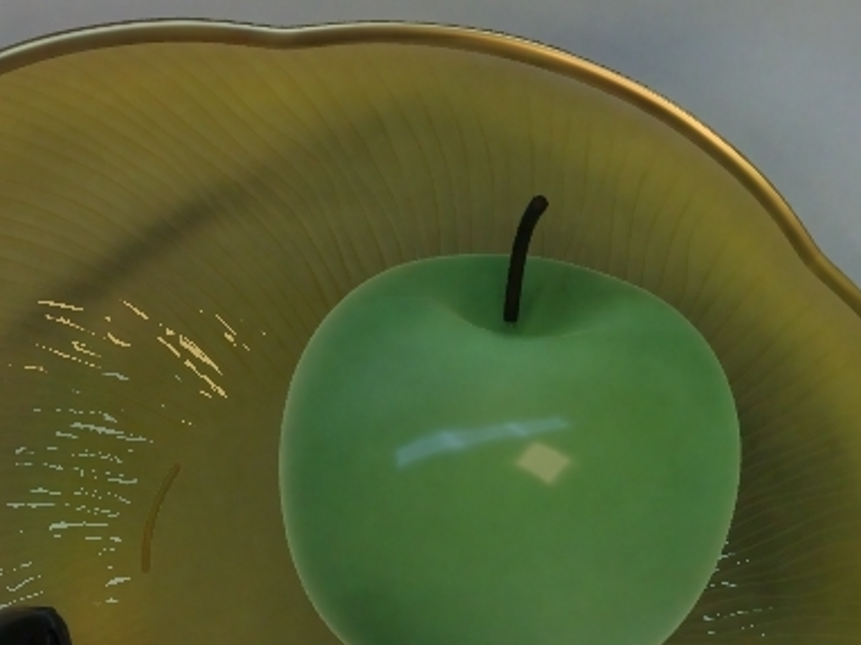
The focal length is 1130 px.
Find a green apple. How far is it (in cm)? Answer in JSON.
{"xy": [545, 401], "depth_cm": 15.5}
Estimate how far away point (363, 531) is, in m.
0.16
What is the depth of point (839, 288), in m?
0.19
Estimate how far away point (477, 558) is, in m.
0.16
